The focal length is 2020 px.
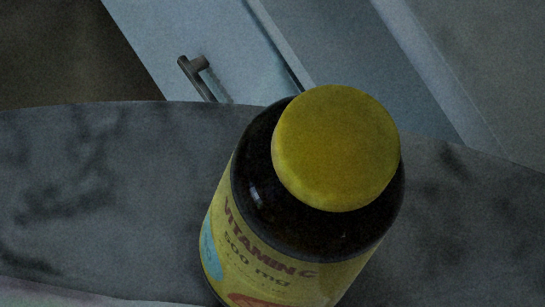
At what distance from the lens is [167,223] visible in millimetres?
1025

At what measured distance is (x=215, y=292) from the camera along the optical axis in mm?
1005

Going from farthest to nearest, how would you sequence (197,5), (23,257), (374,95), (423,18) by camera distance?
(197,5) → (374,95) → (423,18) → (23,257)

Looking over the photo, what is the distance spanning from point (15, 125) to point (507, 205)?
260 millimetres

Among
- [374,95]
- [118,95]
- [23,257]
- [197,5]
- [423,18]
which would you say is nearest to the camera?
[23,257]

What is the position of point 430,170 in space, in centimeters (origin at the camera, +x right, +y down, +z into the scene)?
(8.3, 0.9, 106.2)

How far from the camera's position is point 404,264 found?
104.0 cm

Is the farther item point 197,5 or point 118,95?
point 118,95

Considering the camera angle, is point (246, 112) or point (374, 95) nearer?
point (246, 112)

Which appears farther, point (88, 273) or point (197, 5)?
point (197, 5)

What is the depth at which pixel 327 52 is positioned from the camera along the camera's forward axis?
145.7 centimetres

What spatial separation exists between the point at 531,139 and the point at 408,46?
0.102 meters

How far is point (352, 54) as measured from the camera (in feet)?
4.790

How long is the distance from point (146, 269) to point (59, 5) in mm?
894

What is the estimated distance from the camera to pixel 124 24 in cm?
174.7

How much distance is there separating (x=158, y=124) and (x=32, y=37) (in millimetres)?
838

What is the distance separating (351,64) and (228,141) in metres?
0.422

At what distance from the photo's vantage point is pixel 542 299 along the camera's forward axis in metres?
1.047

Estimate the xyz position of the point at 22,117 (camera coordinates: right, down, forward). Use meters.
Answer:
(-0.128, -0.019, 1.031)

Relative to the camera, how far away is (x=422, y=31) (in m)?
1.244

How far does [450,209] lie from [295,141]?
200 millimetres

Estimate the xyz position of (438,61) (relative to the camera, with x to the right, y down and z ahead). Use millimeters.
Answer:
(103, -56, 1245)

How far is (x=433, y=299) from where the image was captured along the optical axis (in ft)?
3.399
